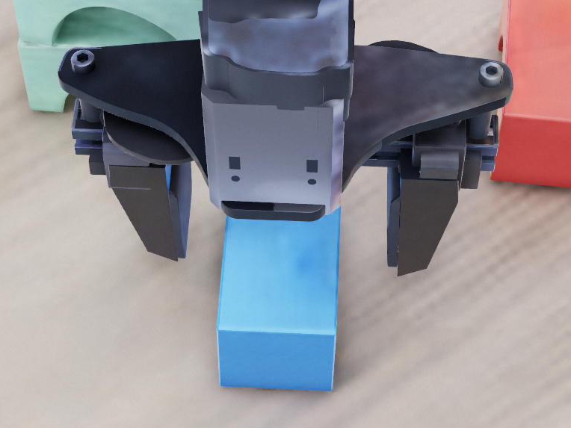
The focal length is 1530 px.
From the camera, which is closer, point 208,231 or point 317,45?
point 317,45

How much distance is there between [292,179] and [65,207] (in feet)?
0.42

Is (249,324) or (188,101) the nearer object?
(188,101)

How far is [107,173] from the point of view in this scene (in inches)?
14.14

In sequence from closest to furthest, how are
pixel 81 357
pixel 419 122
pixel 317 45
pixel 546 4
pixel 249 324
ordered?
pixel 317 45 < pixel 419 122 < pixel 249 324 < pixel 81 357 < pixel 546 4

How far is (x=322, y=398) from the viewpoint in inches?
15.61

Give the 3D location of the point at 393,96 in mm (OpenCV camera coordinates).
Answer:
(24, -26, 343)

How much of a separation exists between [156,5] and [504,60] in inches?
3.88

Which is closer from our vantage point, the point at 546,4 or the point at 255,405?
the point at 255,405

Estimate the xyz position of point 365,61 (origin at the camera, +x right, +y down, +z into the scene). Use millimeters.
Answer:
(18, -35, 349)

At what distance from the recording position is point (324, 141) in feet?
1.01

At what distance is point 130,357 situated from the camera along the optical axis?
40.3 cm

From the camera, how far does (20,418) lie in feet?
1.29

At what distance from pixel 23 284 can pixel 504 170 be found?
0.451ft

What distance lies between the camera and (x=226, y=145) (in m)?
0.31

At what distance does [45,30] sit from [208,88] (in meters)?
0.13

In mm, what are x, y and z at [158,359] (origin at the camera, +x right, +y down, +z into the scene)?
(-34, 38, 403)

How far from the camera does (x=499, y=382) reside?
1.311 feet

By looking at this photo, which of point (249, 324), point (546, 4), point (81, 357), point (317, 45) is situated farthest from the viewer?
point (546, 4)

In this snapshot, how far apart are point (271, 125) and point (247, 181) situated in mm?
20

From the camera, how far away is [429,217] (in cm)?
36.7

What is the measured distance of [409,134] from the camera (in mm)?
340
